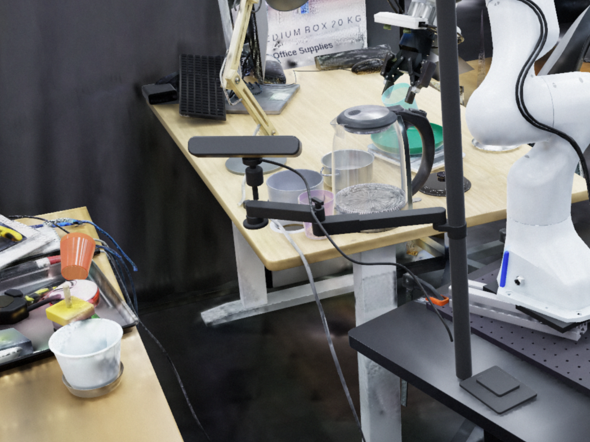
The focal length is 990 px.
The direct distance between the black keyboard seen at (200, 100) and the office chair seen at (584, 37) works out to 1.1 m.
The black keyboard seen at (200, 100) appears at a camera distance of 2.8 m.
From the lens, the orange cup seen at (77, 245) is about 2.1 m away.
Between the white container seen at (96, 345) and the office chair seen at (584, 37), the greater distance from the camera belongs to the office chair.
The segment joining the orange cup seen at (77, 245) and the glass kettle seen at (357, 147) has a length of 0.6 m.
